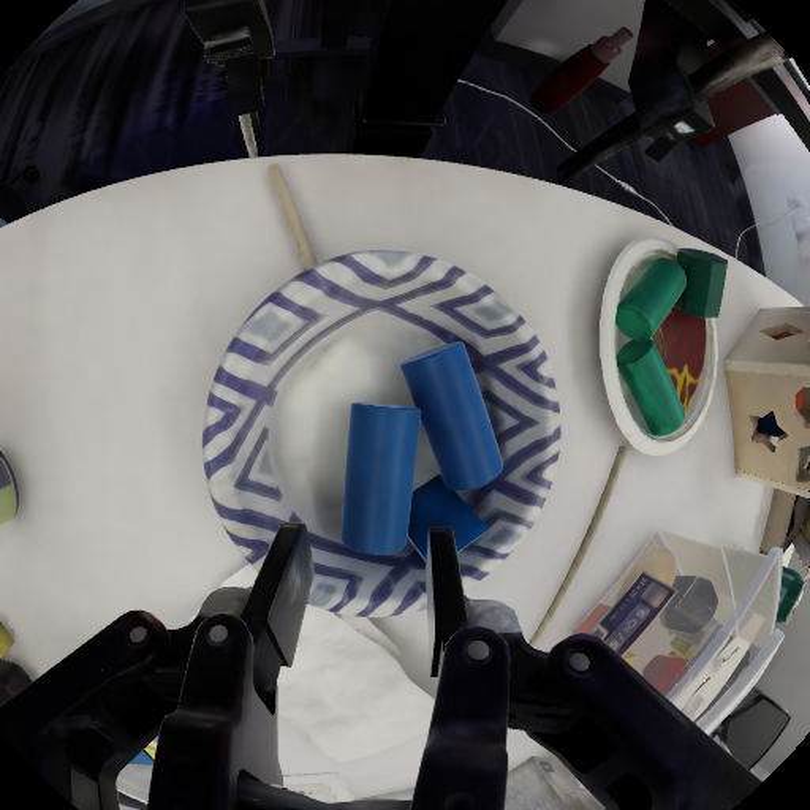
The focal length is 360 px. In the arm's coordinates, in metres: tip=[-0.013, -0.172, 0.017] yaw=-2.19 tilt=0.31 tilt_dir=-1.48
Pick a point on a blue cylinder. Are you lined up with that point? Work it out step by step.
Blue cylinder: at (446, 420)
Where the gripper would land: (354, 499)
Offset right in the image ≈ 0.037 m
Offset up in the image ≈ 0.030 m
Image right, in the arm's axes = (cos(yaw), sin(yaw)) = (cos(-2.19), sin(-2.19)) = (-0.580, -0.814)
Image up, in the arm's axes = (-sin(yaw), cos(yaw)) = (0.814, -0.580)
Move = offset right × image right + offset up × image up = 0.037 × (-0.580, -0.814) + 0.030 × (0.814, -0.580) = (0.003, -0.048) m
Goal = tip + move = (-0.013, -0.172) + (0.003, -0.048) = (-0.010, -0.220) m
Length of the move = √(0.003² + (-0.048)²) = 0.048 m
Lined up (within 0.02 m)? 0.048 ≥ 0.02, so no
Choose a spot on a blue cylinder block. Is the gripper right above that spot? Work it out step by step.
Blue cylinder block: at (383, 473)
Where the gripper would land: (354, 499)
Offset right in the image ≈ 0.010 m
Offset up in the image ≈ 0.011 m
Image right, in the arm's axes = (cos(yaw), sin(yaw)) = (cos(-2.19), sin(-2.19)) = (-0.580, -0.814)
Image up, in the arm's axes = (-sin(yaw), cos(yaw)) = (0.814, -0.580)
Move = offset right × image right + offset up × image up = 0.010 × (-0.580, -0.814) + 0.011 × (0.814, -0.580) = (0.003, -0.015) m
Goal = tip + move = (-0.013, -0.172) + (0.003, -0.015) = (-0.010, -0.187) m
Length of the move = √(0.003² + (-0.015)²) = 0.015 m
Lined up (within 0.02 m)? 0.015 < 0.02, so yes
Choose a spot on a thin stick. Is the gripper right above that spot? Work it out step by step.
Thin stick: at (606, 495)
Where the gripper would land: (354, 499)
Offset right in the image ≈ 0.165 m
Offset up in the image ≈ -0.031 m
Image right, in the arm's axes = (cos(yaw), sin(yaw)) = (cos(-2.19), sin(-2.19)) = (-0.580, -0.814)
Image up, in the arm's axes = (-sin(yaw), cos(yaw)) = (0.814, -0.580)
Move = offset right × image right + offset up × image up = 0.165 × (-0.580, -0.814) + (-0.031) × (0.814, -0.580) = (-0.121, -0.116) m
Goal = tip + move = (-0.013, -0.172) + (-0.121, -0.116) = (-0.134, -0.288) m
Length of the move = √((-0.121)² + (-0.116)²) = 0.168 m
Lined up (within 0.02 m)? 0.168 ≥ 0.02, so no
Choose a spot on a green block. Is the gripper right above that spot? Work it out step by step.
Green block: at (700, 302)
Where the gripper would land: (354, 499)
Offset right in the image ≈ 0.222 m
Offset up in the image ≈ 0.100 m
Image right, in the arm's axes = (cos(yaw), sin(yaw)) = (cos(-2.19), sin(-2.19)) = (-0.580, -0.814)
Image up, in the arm's axes = (-sin(yaw), cos(yaw)) = (0.814, -0.580)
Move = offset right × image right + offset up × image up = 0.222 × (-0.580, -0.814) + 0.100 × (0.814, -0.580) = (-0.047, -0.239) m
Goal = tip + move = (-0.013, -0.172) + (-0.047, -0.239) = (-0.060, -0.411) m
Length of the move = √((-0.047)² + (-0.239)²) = 0.244 m
Lined up (within 0.02 m)? 0.244 ≥ 0.02, so no
